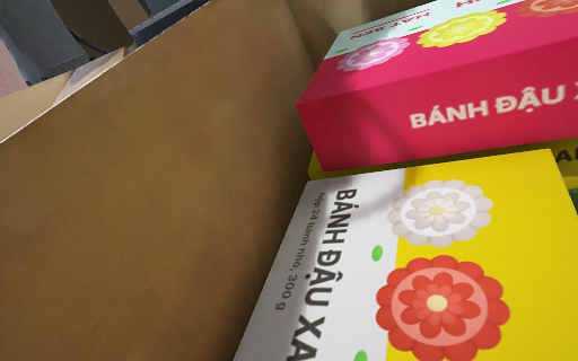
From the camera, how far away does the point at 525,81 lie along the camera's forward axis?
0.17 m

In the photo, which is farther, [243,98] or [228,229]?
[243,98]

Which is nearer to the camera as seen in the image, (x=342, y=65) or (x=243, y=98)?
(x=243, y=98)

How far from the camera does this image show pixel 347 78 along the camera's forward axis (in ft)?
0.72

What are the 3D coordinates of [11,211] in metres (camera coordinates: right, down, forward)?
(-0.072, 0.008, 0.094)

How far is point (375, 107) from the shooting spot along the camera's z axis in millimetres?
202

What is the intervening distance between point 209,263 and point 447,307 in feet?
0.32

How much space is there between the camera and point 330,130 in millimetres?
220

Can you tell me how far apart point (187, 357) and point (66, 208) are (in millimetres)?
74

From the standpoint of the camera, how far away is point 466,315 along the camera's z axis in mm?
130

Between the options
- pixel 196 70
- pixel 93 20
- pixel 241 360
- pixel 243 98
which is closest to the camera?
pixel 241 360

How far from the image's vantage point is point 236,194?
0.627 ft

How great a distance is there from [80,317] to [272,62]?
20.0 centimetres

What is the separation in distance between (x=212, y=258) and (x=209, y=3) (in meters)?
0.13

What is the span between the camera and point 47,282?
9.9 cm

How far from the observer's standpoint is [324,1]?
1.053 ft

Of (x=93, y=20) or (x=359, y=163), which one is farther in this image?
(x=93, y=20)

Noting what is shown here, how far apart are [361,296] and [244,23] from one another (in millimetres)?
174

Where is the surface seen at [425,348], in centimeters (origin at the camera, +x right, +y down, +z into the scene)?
(4.7, 5.8, 12.7)

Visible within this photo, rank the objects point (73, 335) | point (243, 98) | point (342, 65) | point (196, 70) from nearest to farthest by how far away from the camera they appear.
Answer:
1. point (73, 335)
2. point (196, 70)
3. point (243, 98)
4. point (342, 65)

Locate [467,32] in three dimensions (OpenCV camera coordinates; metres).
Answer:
(0.100, -0.083, 0.203)

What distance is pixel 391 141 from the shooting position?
0.21 metres

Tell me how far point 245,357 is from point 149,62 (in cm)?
12.8
